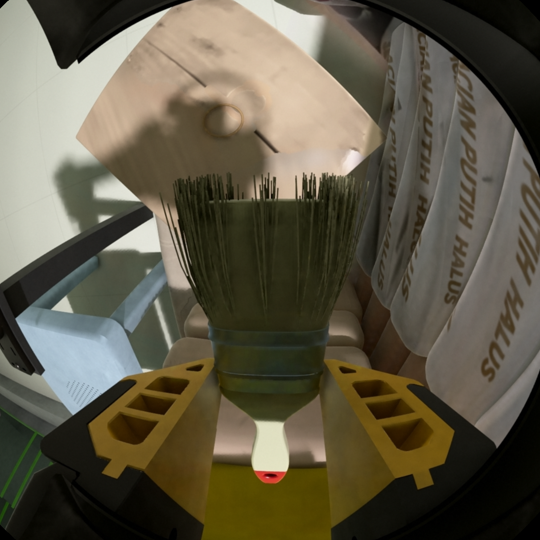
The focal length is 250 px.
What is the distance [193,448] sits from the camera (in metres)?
0.057

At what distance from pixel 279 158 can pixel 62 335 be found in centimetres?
48.9

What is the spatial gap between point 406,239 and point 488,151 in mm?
180

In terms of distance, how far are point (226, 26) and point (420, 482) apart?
0.409 meters

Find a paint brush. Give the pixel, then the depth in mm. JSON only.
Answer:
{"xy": [285, 310], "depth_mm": 68}

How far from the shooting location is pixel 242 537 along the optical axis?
0.512 ft

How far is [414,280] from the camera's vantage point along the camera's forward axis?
0.276 metres

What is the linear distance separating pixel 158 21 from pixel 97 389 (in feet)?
2.251

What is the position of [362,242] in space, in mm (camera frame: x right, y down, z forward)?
(186, -54, 488)

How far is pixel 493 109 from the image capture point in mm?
143

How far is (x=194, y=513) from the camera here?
0.049 metres

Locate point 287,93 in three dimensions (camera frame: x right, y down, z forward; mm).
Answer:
(23, -219, 263)

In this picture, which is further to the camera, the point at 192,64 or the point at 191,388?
the point at 192,64

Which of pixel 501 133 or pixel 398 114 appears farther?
pixel 398 114

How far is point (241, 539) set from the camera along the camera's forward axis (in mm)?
154

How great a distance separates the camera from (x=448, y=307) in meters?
0.228

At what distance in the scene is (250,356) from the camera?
76mm

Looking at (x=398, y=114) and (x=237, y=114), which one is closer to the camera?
(x=237, y=114)
